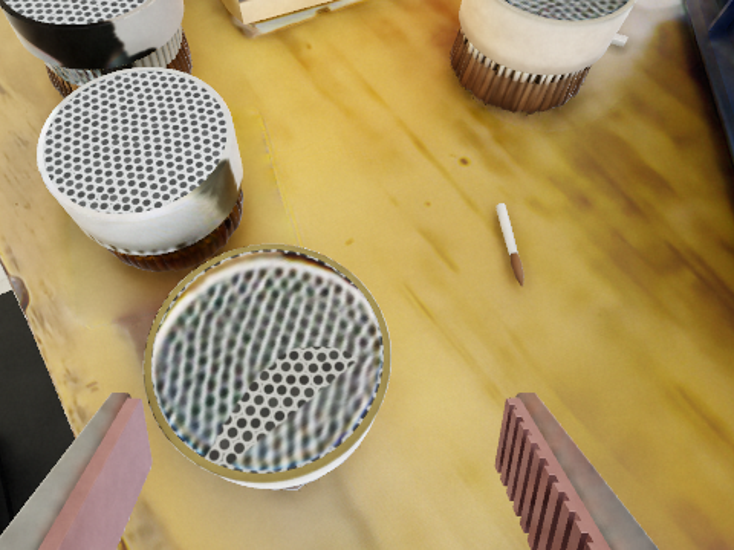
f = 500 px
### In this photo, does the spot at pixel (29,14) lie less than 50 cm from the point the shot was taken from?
yes

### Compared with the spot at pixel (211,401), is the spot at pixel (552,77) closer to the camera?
no

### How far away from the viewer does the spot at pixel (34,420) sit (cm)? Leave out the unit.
61.9

